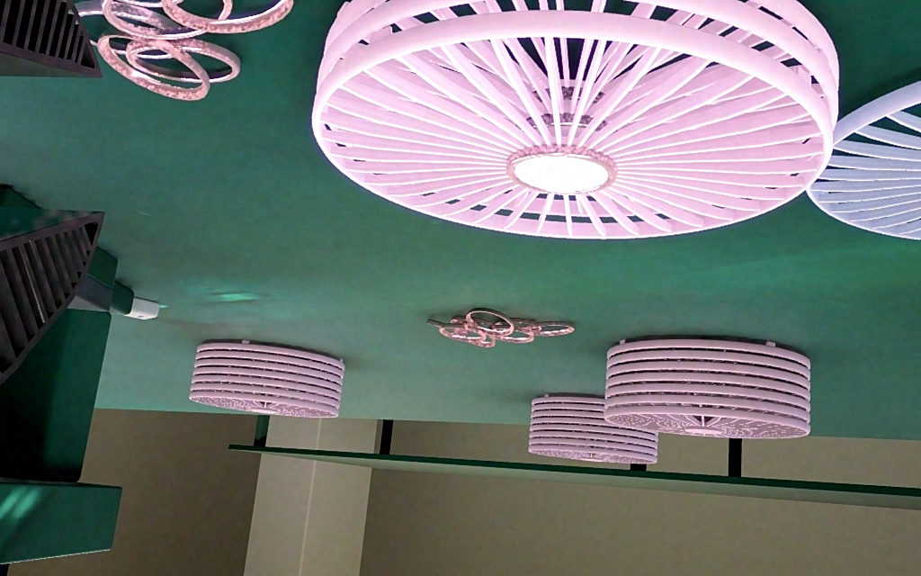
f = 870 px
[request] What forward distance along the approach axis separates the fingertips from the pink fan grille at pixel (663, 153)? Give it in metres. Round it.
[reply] 0.07 meters
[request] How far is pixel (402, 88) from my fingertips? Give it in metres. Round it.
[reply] 0.08 meters
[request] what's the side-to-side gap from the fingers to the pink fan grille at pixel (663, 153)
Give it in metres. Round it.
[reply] right 0.13 meters
